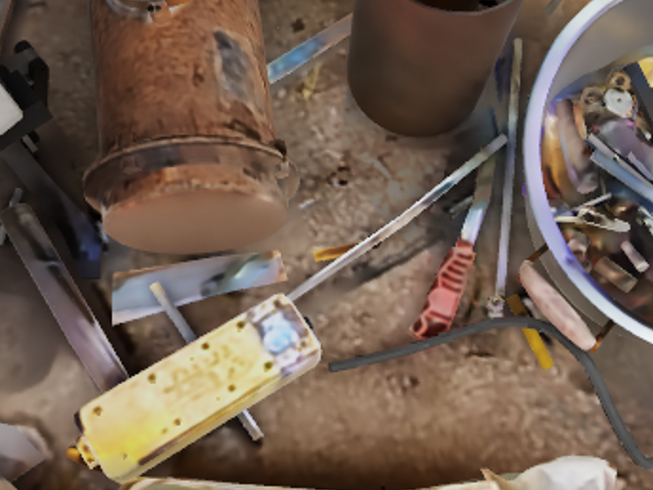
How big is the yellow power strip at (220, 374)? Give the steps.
Actual size ~ 19.4 cm
Edge pixels: (82, 457), (310, 321)
Apparent size = sqrt((310 - 82)**2 + (457 - 321)**2) = 265 px
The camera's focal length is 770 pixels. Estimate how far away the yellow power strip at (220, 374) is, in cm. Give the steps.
Depth = focal length * actual size / apparent size = 770 * 19.4 / 265 = 56.4 cm
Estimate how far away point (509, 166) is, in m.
0.704
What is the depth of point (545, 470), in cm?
50.7
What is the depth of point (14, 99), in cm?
47.1
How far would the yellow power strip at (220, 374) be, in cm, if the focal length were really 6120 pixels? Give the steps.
Depth = focal length * actual size / apparent size = 6120 * 19.4 / 265 = 448.0 cm
